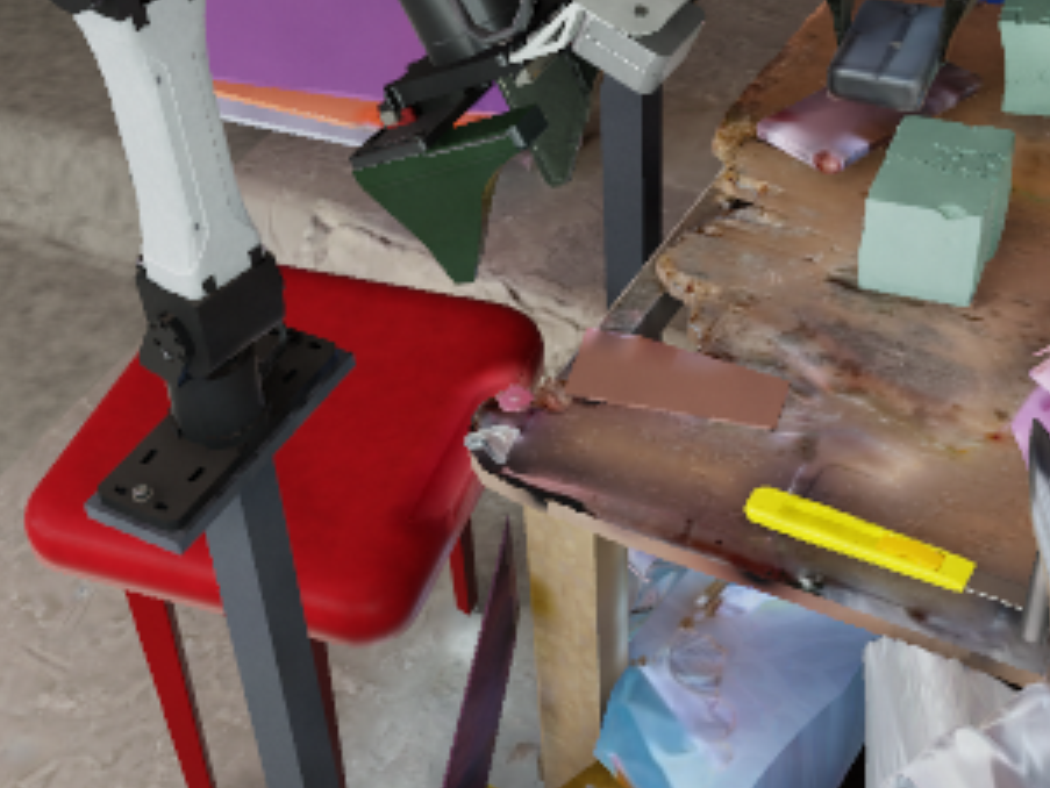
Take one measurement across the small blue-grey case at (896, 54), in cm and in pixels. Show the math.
Real size ≈ 7.5 cm
Endpoints: (839, 45), (938, 61)
Size in the image = √((938 − 839)² + (61 − 45)²) = 100 px
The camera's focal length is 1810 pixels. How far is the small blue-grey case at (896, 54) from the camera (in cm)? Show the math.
Distance from the camera = focal length × real size / size in the image = 1810 × 7.5 / 100 = 135.8 cm
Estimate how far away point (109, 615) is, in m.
2.115
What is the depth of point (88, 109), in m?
2.702
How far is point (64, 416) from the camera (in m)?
2.386
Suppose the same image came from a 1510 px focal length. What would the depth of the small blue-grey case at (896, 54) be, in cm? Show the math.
Distance from the camera = focal length × real size / size in the image = 1510 × 7.5 / 100 = 113.2 cm
